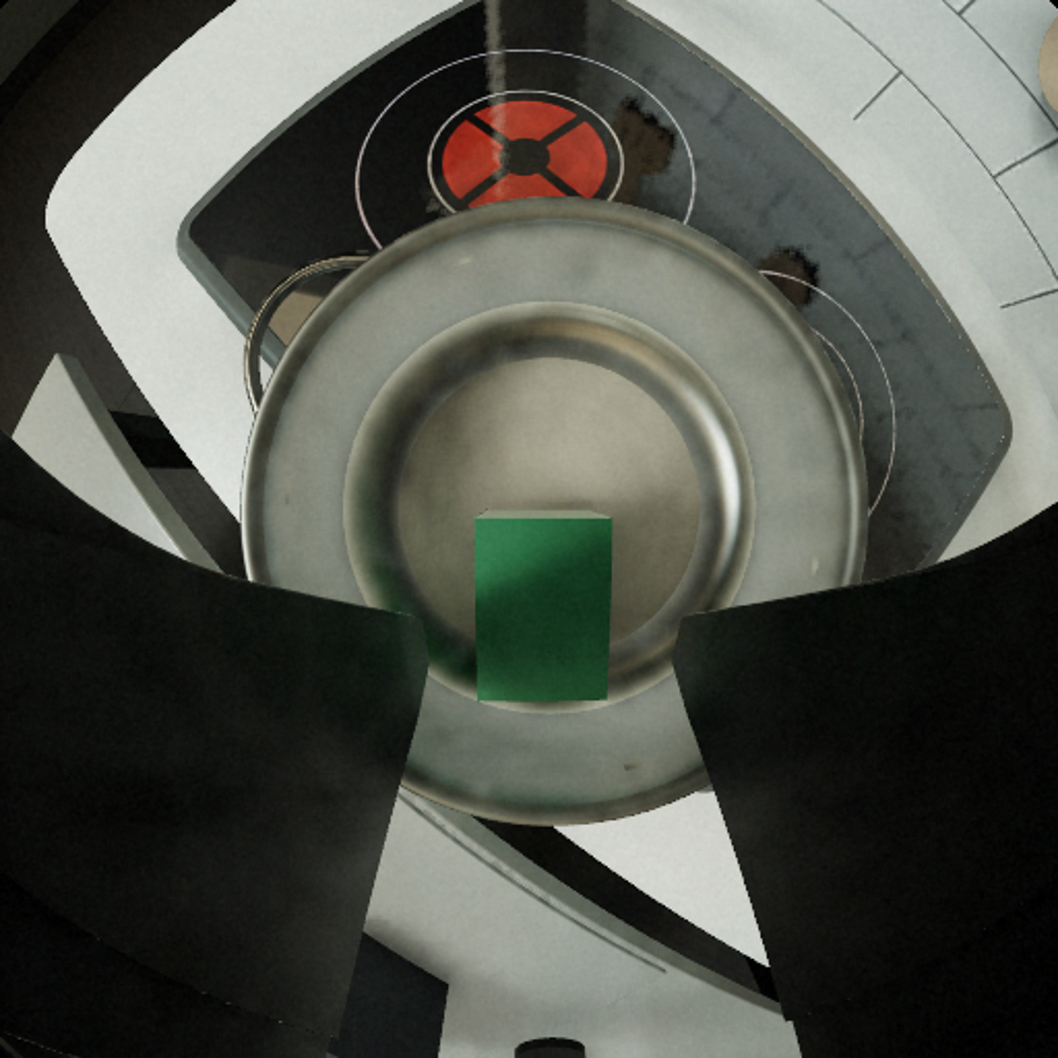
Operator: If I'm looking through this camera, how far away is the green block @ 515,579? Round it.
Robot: 0.10 meters
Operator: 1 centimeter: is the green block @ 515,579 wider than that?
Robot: Yes
